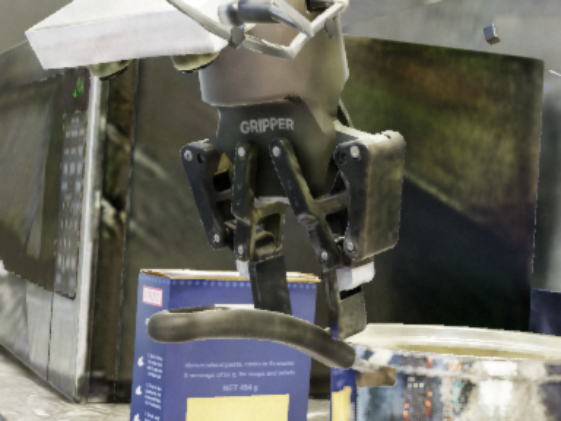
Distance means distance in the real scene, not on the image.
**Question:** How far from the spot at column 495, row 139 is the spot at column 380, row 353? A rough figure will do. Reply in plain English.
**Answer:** Somewhere around 21 inches.

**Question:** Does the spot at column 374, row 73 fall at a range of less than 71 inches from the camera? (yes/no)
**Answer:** Yes

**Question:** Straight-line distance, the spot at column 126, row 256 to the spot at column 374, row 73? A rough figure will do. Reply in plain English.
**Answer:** They're about 11 inches apart.

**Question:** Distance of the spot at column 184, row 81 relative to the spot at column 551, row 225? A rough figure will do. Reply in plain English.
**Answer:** roughly 19 inches

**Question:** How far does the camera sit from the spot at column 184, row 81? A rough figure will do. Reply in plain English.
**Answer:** 39 inches from the camera.

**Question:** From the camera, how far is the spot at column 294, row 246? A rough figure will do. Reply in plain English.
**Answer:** Around 40 inches.

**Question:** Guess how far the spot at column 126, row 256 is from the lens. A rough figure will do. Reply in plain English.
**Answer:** Roughly 38 inches.

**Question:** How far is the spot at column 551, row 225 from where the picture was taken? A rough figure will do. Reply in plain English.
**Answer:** The camera is 49 inches from the spot at column 551, row 225.

